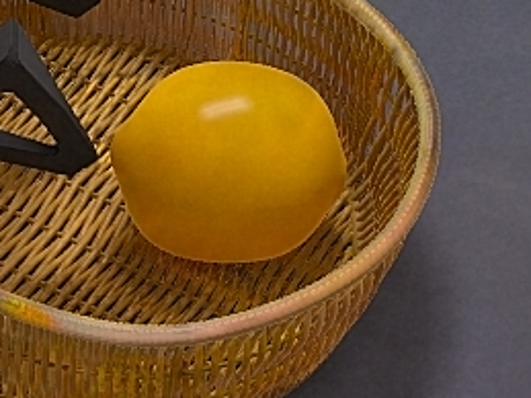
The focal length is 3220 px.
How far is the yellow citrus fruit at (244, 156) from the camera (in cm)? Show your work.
Real span ~ 8.6 cm
Endpoints: (123, 197), (335, 126)
Span in pixels = sqrt((335 - 123)**2 + (197 - 126)**2) = 224 px
Distance from the camera = focal length * real span / span in pixels = 3220 * 8.6 / 224 = 123.6 cm
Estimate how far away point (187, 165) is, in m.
1.22
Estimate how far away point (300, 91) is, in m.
1.25
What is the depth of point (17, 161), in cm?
119.2
